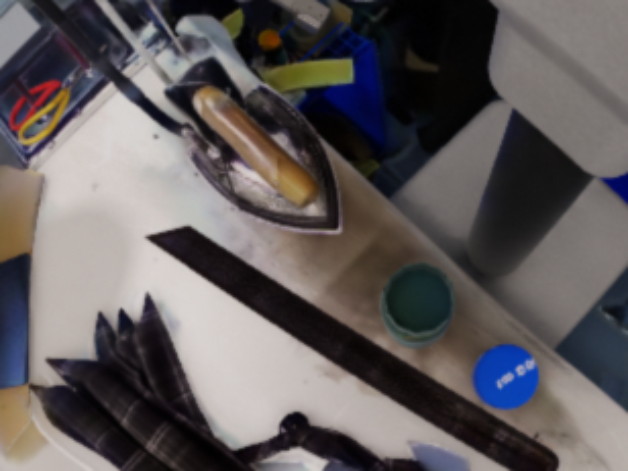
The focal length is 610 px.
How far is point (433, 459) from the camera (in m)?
0.66
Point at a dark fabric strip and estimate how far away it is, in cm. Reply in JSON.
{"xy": [231, 276], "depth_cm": 73.5}
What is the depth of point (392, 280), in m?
0.58
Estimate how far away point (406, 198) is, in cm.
129.2
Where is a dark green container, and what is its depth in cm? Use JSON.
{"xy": [419, 310], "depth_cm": 57.9}
